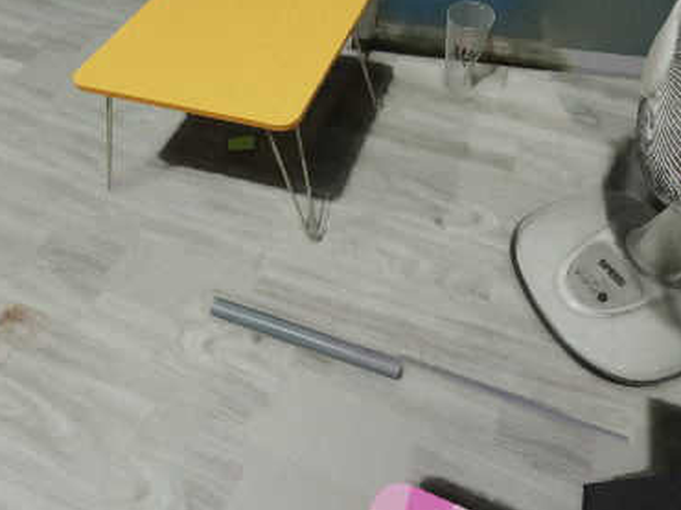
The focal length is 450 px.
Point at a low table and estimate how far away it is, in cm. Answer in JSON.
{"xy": [221, 24], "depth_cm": 75.5}
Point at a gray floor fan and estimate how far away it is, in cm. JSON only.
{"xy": [648, 323], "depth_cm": 73.7}
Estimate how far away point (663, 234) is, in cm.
72.0
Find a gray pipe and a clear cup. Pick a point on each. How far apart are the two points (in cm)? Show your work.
Gray pipe: at (370, 363), depth ~ 69.7 cm
Clear cup: at (468, 43), depth ~ 97.4 cm
Offset in the image plane ~ 65.3 cm
Depth offset = 97.4 - 69.7 = 27.7 cm
Distance = sqrt(offset in the image plane**2 + depth offset**2) = sqrt(65.3**2 + 27.7**2) = 70.9 cm
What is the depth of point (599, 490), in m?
0.606
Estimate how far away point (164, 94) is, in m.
0.658
